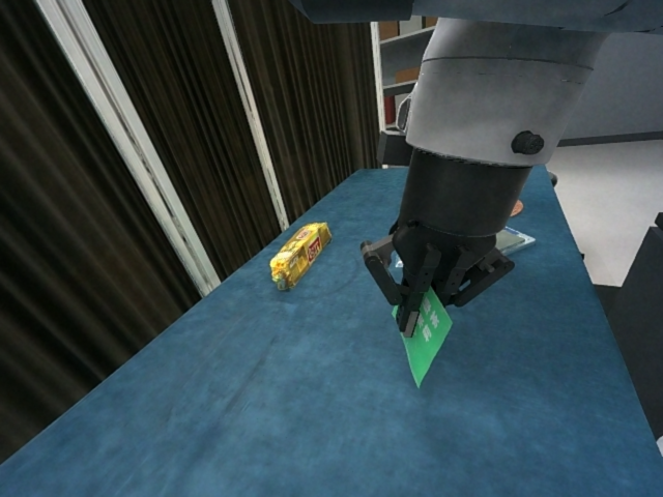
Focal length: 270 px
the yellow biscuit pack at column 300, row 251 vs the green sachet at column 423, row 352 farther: The yellow biscuit pack
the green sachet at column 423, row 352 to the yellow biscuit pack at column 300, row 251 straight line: 31.8 centimetres
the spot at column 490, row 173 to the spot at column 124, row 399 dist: 47.8 centimetres
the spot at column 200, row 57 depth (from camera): 64.9 centimetres
